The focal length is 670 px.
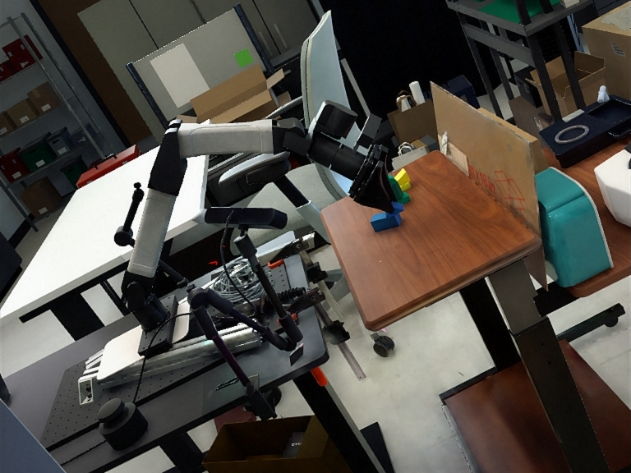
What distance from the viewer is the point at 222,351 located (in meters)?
1.160

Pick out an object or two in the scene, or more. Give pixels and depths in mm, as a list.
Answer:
- black tray [594,126]: 1631 mm

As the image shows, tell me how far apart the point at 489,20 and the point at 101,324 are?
1827mm

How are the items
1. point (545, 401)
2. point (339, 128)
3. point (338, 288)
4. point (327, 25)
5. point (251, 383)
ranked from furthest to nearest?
1. point (338, 288)
2. point (327, 25)
3. point (545, 401)
4. point (339, 128)
5. point (251, 383)

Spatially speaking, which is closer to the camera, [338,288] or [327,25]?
[327,25]

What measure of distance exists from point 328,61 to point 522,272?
1111mm

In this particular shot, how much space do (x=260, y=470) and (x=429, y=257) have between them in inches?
40.47

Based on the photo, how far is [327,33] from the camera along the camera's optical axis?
2.122 metres

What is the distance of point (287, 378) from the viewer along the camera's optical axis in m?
1.224

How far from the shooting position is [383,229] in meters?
1.472

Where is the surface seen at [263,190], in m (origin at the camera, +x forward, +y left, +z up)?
(2.659, 0.208, 0.185)

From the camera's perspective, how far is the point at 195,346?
1355 mm

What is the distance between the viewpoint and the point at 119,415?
1.258 metres

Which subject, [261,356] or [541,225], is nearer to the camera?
[541,225]

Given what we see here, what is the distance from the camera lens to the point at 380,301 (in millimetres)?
1238

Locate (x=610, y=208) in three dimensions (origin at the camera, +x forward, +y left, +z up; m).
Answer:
(1.364, -0.603, 0.056)

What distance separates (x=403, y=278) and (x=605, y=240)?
1.206 ft

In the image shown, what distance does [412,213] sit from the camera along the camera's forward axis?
147.8cm
